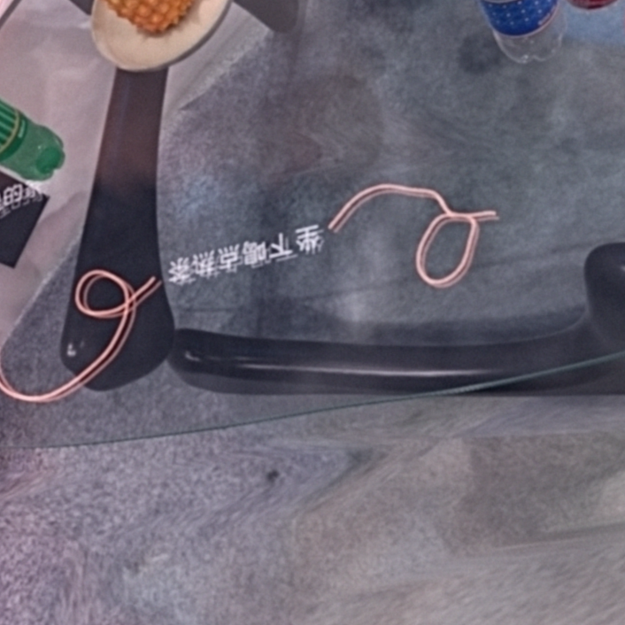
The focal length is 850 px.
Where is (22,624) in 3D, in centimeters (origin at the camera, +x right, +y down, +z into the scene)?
(-40.8, 43.7, 130.2)

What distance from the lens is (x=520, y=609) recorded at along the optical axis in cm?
100.2

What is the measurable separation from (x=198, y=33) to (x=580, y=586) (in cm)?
75.9

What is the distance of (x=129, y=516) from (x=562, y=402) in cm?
63.5

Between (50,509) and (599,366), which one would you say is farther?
(50,509)

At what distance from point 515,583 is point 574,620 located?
74 millimetres

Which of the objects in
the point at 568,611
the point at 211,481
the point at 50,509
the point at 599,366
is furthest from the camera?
the point at 50,509

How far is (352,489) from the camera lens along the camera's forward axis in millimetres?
1130

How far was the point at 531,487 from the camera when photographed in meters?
1.029

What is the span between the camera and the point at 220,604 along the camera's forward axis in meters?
1.172

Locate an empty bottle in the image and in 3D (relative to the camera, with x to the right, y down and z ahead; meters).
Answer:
[520,0], at (0.166, -0.250, 0.645)

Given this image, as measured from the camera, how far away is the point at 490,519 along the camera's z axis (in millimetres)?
1042

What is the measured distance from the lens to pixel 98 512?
4.253 feet

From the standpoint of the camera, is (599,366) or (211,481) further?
(211,481)

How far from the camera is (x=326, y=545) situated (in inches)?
44.38

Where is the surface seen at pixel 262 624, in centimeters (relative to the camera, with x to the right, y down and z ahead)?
(-6.0, 39.2, 113.9)

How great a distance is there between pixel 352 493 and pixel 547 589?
0.880ft

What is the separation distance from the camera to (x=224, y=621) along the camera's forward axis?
1.163 metres
